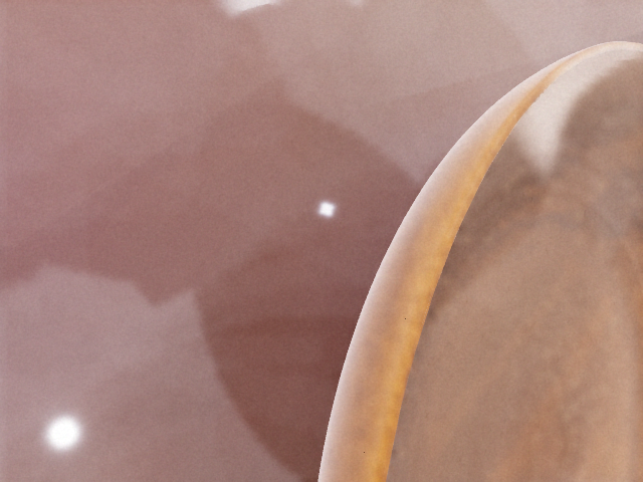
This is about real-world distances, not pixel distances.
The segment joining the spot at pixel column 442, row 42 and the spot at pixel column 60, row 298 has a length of 6.1 inches.
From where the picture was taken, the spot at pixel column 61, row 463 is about 5.2 inches away.
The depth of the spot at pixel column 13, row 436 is 4.9 inches.
